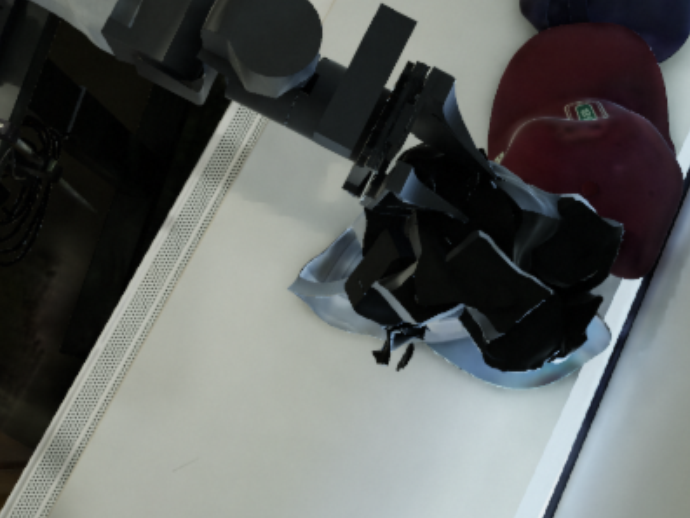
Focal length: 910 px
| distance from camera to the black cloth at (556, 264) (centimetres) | 72.5 |
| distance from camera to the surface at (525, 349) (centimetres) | 70.7 |
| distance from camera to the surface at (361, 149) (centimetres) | 62.1 |
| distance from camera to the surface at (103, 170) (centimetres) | 145.8 |
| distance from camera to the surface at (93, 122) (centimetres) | 135.9 |
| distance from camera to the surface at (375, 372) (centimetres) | 87.2 |
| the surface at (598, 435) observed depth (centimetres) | 73.6 |
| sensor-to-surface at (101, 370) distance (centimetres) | 107.8 |
